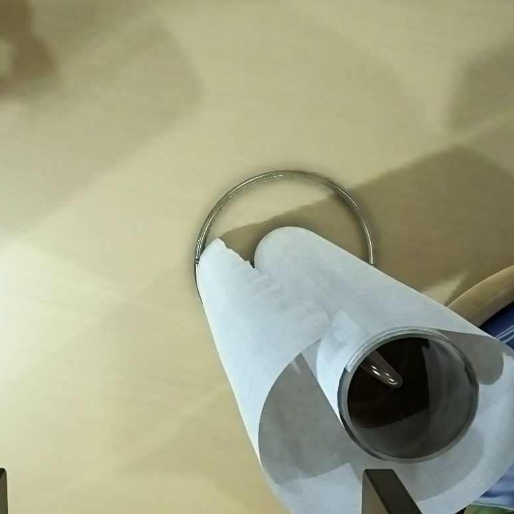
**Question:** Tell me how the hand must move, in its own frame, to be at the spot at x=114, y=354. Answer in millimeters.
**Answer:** left by 48 / down by 55 / forward by 338

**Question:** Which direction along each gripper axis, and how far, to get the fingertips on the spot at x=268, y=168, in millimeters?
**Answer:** right by 59 / up by 76 / forward by 336

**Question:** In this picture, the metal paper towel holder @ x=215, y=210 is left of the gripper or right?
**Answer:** right

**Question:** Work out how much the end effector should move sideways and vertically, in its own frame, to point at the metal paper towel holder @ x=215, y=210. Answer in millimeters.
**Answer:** right by 23 / up by 48

